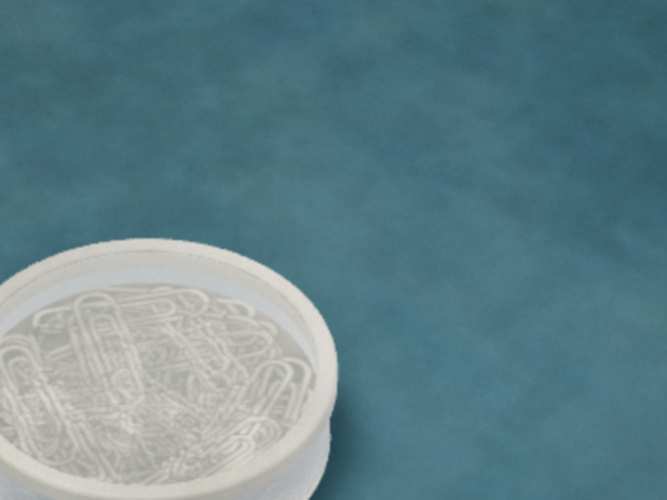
1. What's the distance between point (320, 368) and point (268, 454)? Report lengths in millimeters.
21
2. What's the distance between point (128, 251) and point (237, 479)? Report lengths in millimeters.
55
3. What's the distance between point (24, 477) and point (325, 425)? Report lengths in millimeters.
47
4. Where along the depth axis is point (268, 454), counting from the camera? Report lengths in millimeters.
596
5. Camera distance of point (320, 368)? Report lengths in millimeters.
610
6. How far is point (237, 479) from where the picture was taken? Report lengths in millimeters.
592
